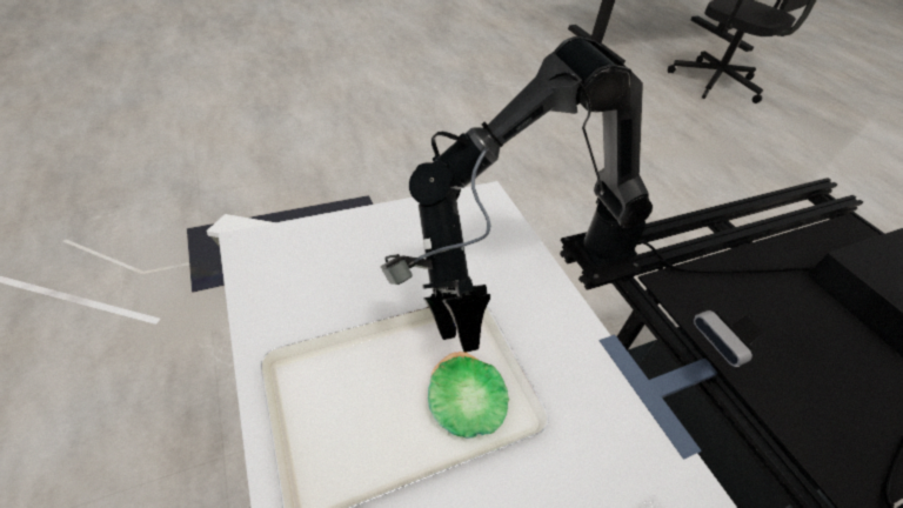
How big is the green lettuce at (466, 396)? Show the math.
Physical size ≈ 11.6 cm
Edges: (428, 389), (507, 405)
Size in the image = √((507 - 428)² + (405 - 389)²) = 81 px
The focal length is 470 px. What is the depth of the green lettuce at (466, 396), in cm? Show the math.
Distance from the camera = focal length × physical size / size in the image = 470 × 11.6 / 81 = 67.3 cm
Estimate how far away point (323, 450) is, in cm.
62.8
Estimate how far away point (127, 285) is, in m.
1.686
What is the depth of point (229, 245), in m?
0.865
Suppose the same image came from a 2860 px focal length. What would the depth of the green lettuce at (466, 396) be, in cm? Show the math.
Distance from the camera = focal length × physical size / size in the image = 2860 × 11.6 / 81 = 409.6 cm
